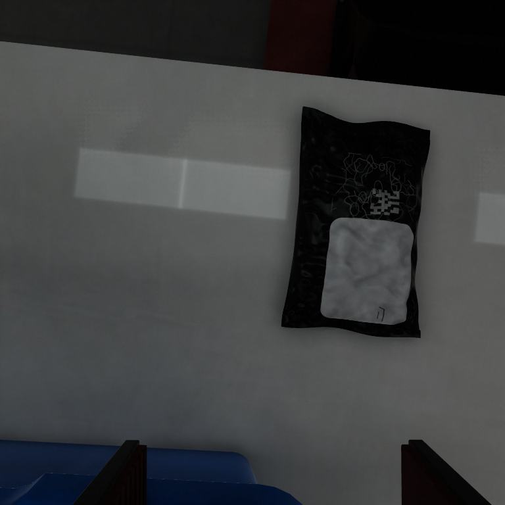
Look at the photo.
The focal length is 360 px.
Q: Which side of the fingers is pixel (452, 47) on, and how far over? Tell me briefly.
A: I'd say 212 millimetres right.
Q: where's the black packet at pixel (375, 229) from the tool tip, lateral vertical and depth
Reply in plain English.
A: To get to the black packet at pixel (375, 229): 62 millimetres right, 89 millimetres up and 70 millimetres forward.
Q: Up-down offset from the TCP line to pixel (396, 256), per the wrist camera? Tell me briefly.
A: 73 millimetres up in the wrist view.
Q: How far do I shift left or right to line up with pixel (396, 256)? Tell me briefly.
A: Roughly 74 millimetres right.
Q: I'm aiming for pixel (388, 301): left or right from here? Tell me briefly.
A: My answer: right.
Q: In gripper-forward terms, how far away is pixel (396, 256) from the tips? Tell me briefly.
A: 70 millimetres from the fingertips.
Q: What advance is still needed to bring the fingertips level with pixel (452, 47)? Tell me briefly.
A: Looks like 255 millimetres.
